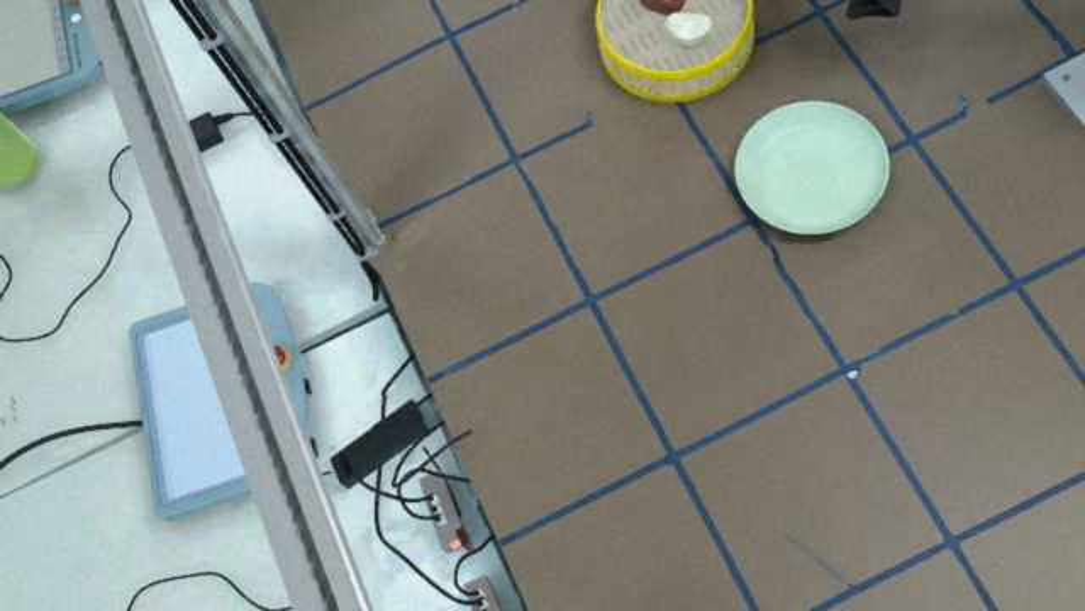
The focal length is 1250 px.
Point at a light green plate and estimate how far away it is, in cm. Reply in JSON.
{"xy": [784, 170], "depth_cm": 167.3}
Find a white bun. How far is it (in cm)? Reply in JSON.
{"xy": [685, 33], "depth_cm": 172.1}
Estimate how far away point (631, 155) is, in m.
1.731
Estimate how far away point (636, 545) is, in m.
1.519
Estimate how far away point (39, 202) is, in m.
1.981
